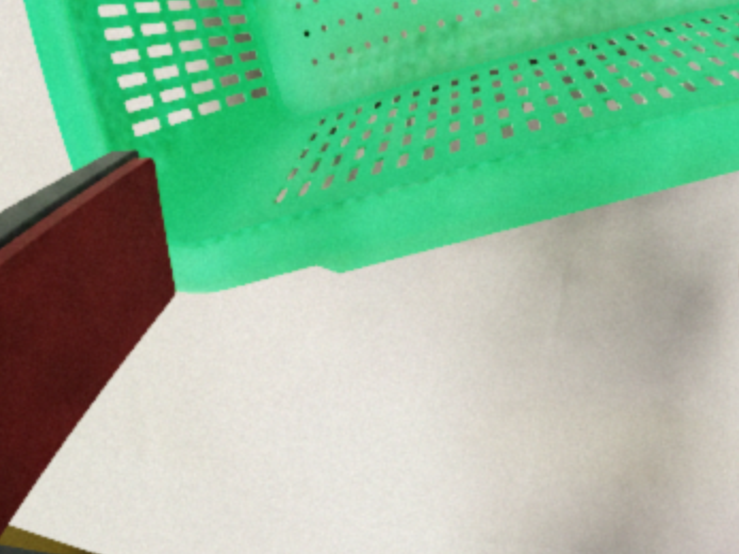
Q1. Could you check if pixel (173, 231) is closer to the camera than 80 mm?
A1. No.

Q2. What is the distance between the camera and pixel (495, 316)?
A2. 29.8 cm.

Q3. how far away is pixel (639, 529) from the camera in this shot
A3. 32.4 cm.

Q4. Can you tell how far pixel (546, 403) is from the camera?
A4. 30.8 cm.

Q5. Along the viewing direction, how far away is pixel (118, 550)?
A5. 38.8 cm.

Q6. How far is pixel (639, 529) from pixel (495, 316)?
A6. 14.1 cm.

